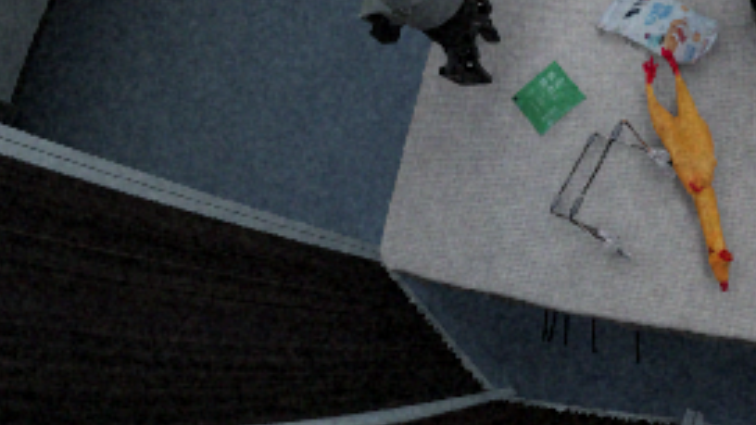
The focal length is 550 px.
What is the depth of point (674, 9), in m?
0.772
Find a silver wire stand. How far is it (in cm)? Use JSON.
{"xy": [615, 243], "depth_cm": 73.2}
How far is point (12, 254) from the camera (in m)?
0.568
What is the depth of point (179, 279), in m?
0.846
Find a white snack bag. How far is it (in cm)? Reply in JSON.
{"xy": [679, 20], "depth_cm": 76.3}
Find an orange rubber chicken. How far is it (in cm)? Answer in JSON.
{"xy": [696, 134], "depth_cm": 69.2}
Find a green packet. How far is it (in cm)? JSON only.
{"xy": [548, 106], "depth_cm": 86.5}
